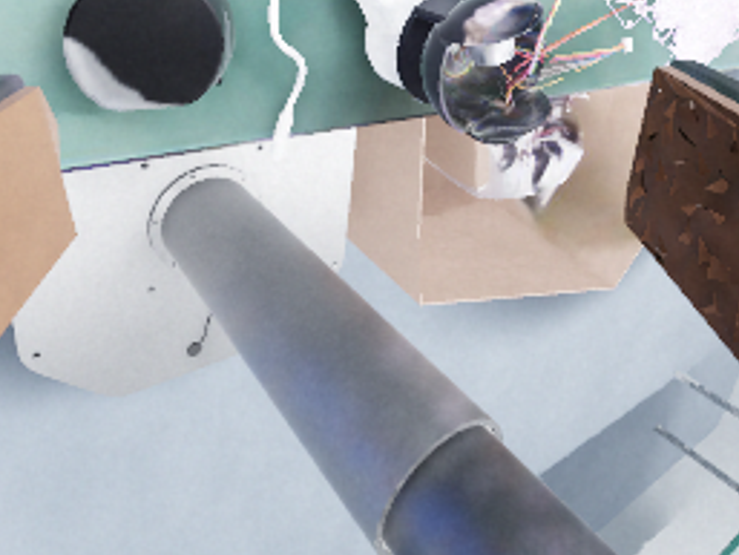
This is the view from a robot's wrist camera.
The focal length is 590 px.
Okay, the surface at <576, 4> versus the surface at <360, 179>: which one's closer to the camera?
From the camera's viewpoint, the closer of the surface at <576, 4> and the surface at <360, 179> is the surface at <576, 4>.
Report the depth difference of the surface at <340, 196> with respect to the surface at <349, 314>. (Unit: centimetres)
The front-to-back separation from the surface at <349, 314> back to the surface at <340, 196> is 44.3 cm.
Need depth of the surface at <487, 222> from the camera. (Unit: centimetres)
The estimated depth of the surface at <487, 222> from the camera is 171.0 cm.
Estimate depth: the surface at <122, 346>. (Unit: centimetres)
In this image, the depth of the surface at <122, 346> is roughly 99.9 cm.
Let me check the distance from the surface at <340, 196> to the surface at <349, 314>. (Unit: centimetres)
The surface at <340, 196> and the surface at <349, 314> are 48.8 cm apart.
Please report the distance between the lens and the surface at <320, 358>. (Unit: centimetres)
The z-distance from the camera to the surface at <320, 358> is 63.1 cm.
Q: distance between the surface at <320, 358> and the surface at <487, 222>? (Unit: centimetres)
The actual distance between the surface at <320, 358> and the surface at <487, 222> is close to 117.7 cm.
How far is it from the surface at <360, 179> over to the surface at <122, 346>? (Unit: centimetres)
The actual distance between the surface at <360, 179> and the surface at <122, 346> is close to 61.7 cm.
